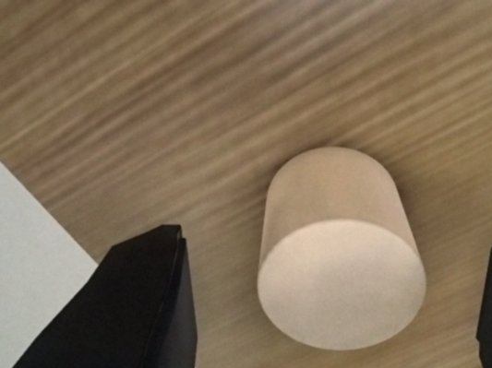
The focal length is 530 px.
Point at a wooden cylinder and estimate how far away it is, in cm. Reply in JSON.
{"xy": [347, 279], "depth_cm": 9.1}
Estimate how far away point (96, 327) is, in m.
0.064
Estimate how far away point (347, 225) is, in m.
0.086
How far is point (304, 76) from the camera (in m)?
0.106
